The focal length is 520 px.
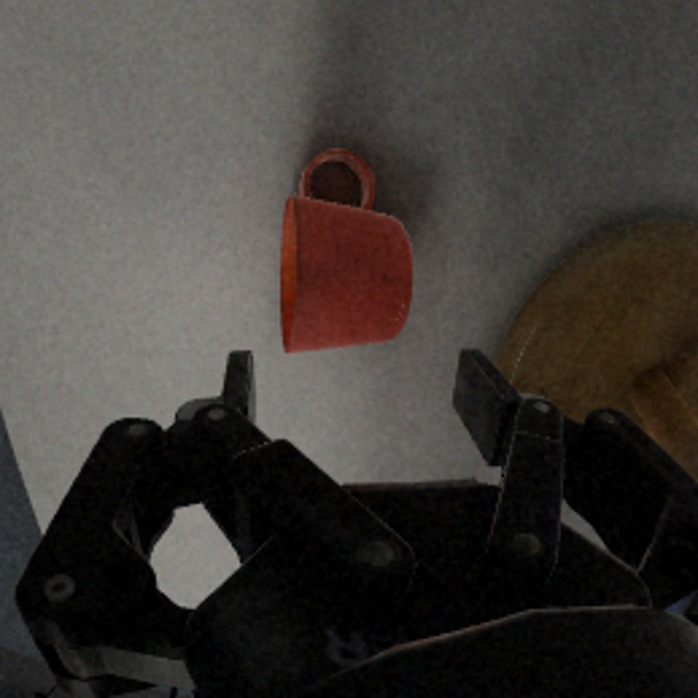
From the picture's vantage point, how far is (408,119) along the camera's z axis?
0.187 m

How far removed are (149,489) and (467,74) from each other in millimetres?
178

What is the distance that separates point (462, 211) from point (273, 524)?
0.503ft

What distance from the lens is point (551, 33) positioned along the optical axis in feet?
0.546

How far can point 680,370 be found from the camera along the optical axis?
0.233m

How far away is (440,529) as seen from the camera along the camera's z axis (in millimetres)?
89

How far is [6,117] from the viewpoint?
0.173 metres

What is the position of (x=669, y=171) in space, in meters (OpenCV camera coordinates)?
(0.144, -0.080, 0.193)

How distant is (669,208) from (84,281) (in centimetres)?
27.1

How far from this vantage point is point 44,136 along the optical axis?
7.09 inches

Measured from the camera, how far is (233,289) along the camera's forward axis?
0.224m

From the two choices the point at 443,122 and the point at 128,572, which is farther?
the point at 443,122

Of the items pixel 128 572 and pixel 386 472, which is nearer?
pixel 128 572

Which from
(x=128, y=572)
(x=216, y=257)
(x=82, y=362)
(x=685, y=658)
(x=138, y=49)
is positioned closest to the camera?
(x=685, y=658)

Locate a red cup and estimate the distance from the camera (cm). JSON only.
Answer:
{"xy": [357, 249], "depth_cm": 16.8}

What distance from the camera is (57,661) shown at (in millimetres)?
69

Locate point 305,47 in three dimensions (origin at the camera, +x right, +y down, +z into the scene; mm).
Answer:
(-12, -112, 171)

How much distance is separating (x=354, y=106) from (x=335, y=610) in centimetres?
17.3
